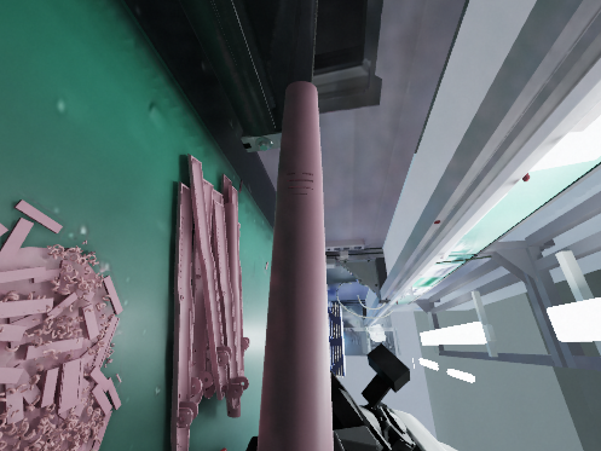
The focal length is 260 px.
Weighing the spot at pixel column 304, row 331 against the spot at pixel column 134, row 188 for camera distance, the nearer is the spot at pixel column 304, row 331.
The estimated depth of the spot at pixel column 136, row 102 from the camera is 24 cm.
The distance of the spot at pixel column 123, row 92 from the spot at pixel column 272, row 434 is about 28 cm.
